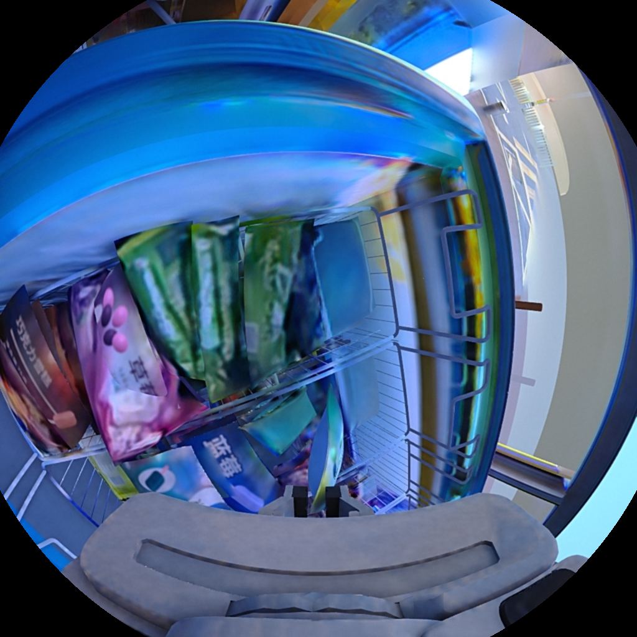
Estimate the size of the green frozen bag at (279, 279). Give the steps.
Real size ≈ 15.7 cm
Opposite edges: (275, 222), (287, 366)
Size in the image = √((287 - 275)² + (366 - 222)²) = 144 px
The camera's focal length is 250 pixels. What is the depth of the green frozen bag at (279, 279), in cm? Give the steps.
Distance from the camera = focal length · real size / size in the image = 250 · 15.7 / 144 = 27.3 cm
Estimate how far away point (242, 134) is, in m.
0.103
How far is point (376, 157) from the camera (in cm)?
16.2
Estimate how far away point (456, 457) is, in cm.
30.7
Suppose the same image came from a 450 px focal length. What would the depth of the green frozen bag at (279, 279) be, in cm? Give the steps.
Distance from the camera = focal length · real size / size in the image = 450 · 15.7 / 144 = 49.1 cm
